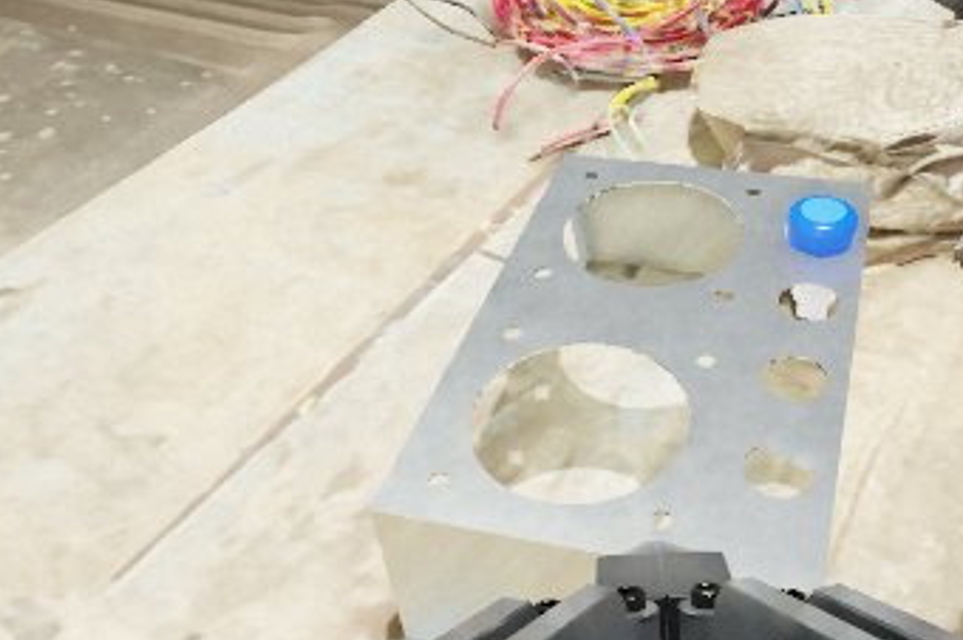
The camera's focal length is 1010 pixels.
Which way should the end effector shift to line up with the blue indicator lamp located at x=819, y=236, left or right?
Right

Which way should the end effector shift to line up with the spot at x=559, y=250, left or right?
Left

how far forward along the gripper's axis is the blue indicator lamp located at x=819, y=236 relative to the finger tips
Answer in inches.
5.9 in

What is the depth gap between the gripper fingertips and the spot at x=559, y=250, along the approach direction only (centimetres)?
16.7 cm

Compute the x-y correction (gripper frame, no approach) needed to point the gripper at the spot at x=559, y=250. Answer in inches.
Left: 1.2 in and up: 2.6 in

